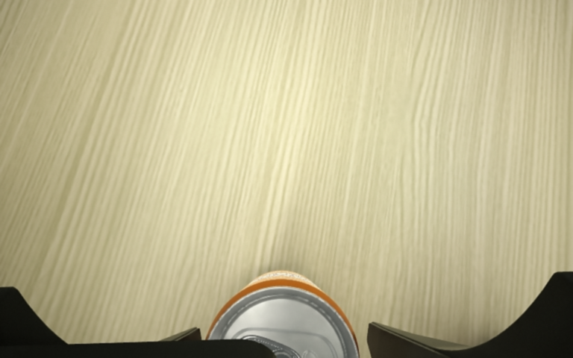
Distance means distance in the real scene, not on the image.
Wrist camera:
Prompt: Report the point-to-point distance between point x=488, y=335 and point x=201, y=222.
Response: Straight line: 197 mm.

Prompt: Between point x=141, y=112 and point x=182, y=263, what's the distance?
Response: My estimate is 111 mm.

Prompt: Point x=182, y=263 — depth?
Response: Around 225 mm.

